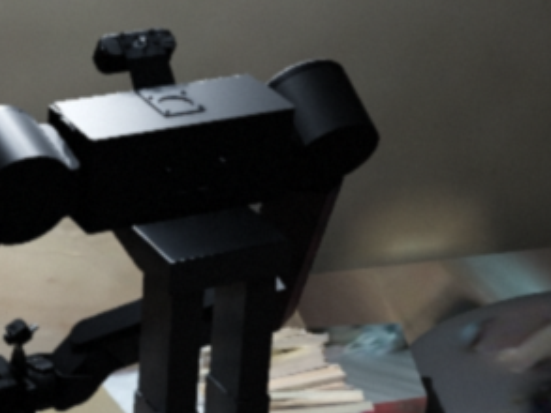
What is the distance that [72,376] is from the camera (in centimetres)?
295.6

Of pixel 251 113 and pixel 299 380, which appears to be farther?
pixel 299 380

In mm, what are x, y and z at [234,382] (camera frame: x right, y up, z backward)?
(-48, -204, -2537)

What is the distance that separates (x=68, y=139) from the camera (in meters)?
2.437

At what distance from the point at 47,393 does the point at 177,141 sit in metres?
0.629

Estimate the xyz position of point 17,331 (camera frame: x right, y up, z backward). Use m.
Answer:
(-0.339, -0.165, -2.901)

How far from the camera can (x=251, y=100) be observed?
2.523 meters

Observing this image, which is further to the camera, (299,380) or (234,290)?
(299,380)

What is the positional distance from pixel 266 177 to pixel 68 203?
0.242 metres

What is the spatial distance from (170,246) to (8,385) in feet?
1.851

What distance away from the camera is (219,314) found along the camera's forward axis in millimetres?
2543

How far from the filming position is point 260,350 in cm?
252.3

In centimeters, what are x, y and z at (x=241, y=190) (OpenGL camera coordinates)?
(-3.9, 1.8, -252.4)

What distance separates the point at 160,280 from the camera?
7.935 feet

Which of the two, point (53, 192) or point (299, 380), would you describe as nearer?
point (53, 192)

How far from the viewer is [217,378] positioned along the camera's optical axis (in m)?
2.574

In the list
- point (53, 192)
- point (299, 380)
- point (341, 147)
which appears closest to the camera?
point (53, 192)

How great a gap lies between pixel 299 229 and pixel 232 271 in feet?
0.991

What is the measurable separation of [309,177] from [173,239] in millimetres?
241

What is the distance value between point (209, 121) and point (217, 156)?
4.8 cm

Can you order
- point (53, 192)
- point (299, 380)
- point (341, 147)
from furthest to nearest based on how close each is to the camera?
point (299, 380), point (341, 147), point (53, 192)

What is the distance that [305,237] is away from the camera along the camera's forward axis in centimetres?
274.3

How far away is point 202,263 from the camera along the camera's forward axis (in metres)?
2.413
